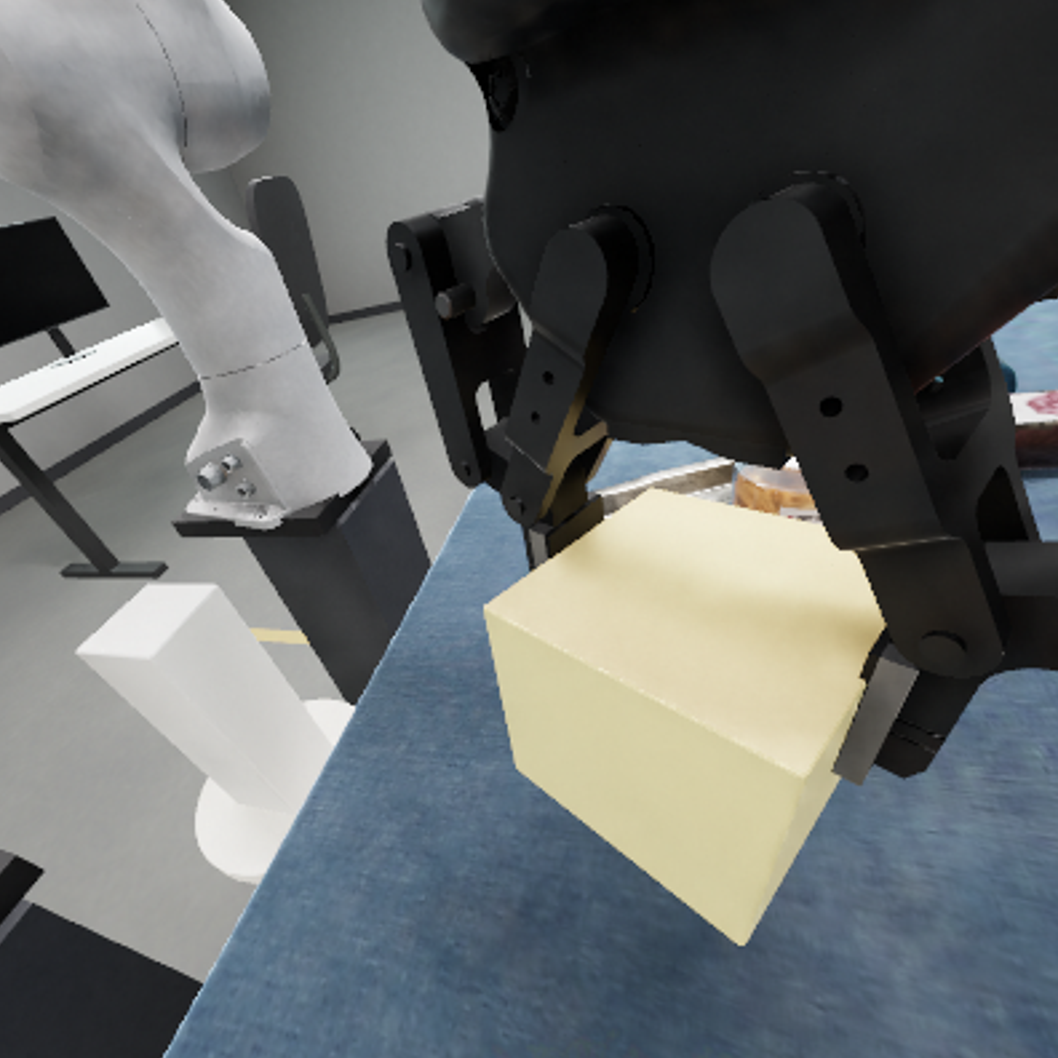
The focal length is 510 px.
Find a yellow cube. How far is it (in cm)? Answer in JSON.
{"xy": [669, 661], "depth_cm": 9.7}
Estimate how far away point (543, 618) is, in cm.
11.3
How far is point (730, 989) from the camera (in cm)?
18.9
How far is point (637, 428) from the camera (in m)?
0.092
